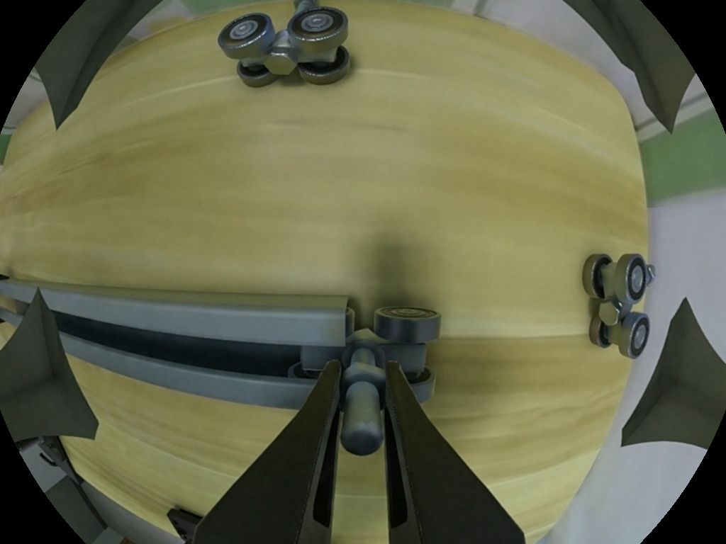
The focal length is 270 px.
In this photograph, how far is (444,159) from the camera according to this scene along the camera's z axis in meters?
0.154

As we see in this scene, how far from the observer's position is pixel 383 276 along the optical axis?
0.157 m

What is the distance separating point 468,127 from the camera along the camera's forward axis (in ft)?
0.502

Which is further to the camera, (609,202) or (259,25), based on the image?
(609,202)

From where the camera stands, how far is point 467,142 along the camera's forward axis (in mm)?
154

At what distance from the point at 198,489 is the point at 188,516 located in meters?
0.058

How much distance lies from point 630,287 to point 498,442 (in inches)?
6.03

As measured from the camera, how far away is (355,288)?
0.514ft

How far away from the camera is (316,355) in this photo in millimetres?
129

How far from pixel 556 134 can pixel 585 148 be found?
0.036 meters

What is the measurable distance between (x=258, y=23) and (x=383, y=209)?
145 mm

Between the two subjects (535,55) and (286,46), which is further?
(535,55)

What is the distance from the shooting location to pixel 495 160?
155 millimetres

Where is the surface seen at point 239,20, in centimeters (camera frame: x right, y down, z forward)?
(-7.7, -15.7, 10.1)

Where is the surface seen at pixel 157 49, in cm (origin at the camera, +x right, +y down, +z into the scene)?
(-20.4, -22.2, 14.2)

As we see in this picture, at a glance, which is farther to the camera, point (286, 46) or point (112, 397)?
point (112, 397)

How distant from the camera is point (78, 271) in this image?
0.494 ft
